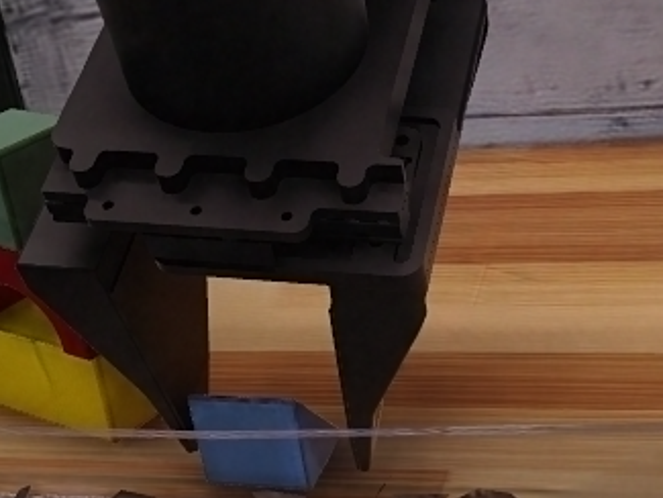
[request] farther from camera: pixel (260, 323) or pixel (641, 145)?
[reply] Pixel (641, 145)
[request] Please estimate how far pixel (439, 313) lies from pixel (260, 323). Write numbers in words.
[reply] Six centimetres
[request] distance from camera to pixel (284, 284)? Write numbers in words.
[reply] Forty-five centimetres
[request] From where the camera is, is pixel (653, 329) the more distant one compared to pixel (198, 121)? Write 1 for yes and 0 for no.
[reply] 1
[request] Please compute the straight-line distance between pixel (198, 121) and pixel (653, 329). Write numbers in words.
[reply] Seventeen centimetres
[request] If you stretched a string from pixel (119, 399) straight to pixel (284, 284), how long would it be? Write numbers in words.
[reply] Ten centimetres
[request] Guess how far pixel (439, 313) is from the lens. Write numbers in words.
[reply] Forty-two centimetres
